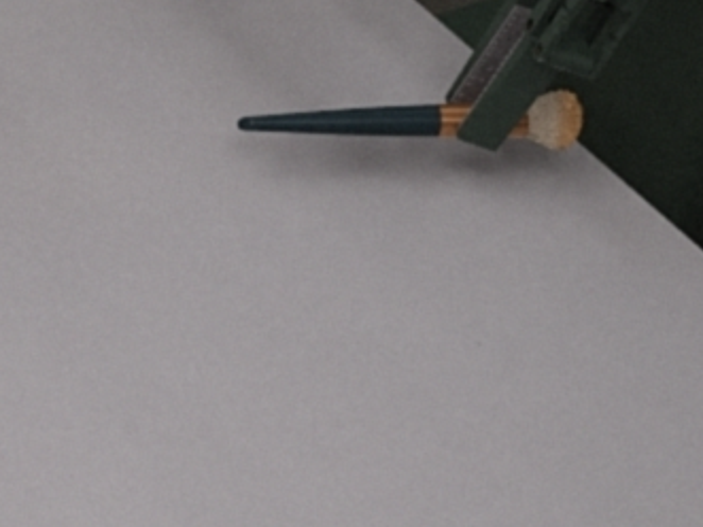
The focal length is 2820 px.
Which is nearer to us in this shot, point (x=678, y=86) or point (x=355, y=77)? point (x=355, y=77)
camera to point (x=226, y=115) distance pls 1.46 m
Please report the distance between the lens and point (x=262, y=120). 1.40 m
